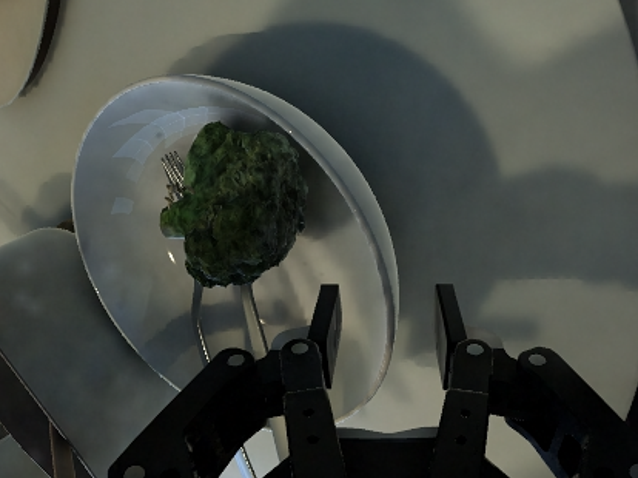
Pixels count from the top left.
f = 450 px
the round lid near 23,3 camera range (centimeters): 23.0
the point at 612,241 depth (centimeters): 15.7
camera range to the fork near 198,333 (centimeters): 22.0
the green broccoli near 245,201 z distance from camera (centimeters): 16.3
